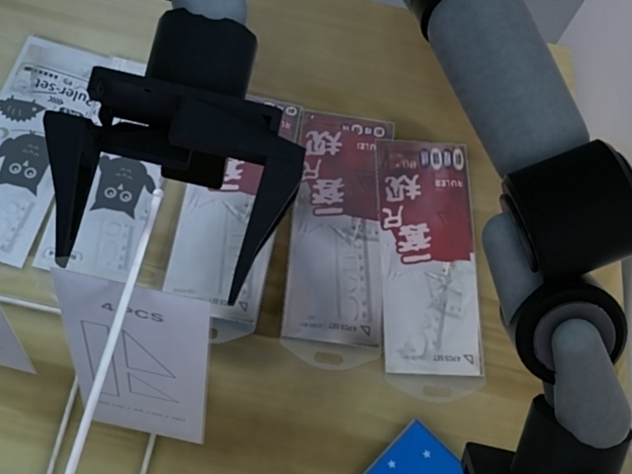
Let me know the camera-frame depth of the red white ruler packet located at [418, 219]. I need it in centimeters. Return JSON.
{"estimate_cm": 75.9}

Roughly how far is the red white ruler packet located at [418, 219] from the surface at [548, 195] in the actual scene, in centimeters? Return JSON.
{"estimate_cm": 31.3}

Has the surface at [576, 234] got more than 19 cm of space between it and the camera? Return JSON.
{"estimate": true}

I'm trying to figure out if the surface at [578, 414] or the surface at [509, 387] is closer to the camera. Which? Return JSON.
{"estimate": "surface at [578, 414]"}

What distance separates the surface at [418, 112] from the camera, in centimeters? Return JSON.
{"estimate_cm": 81.2}

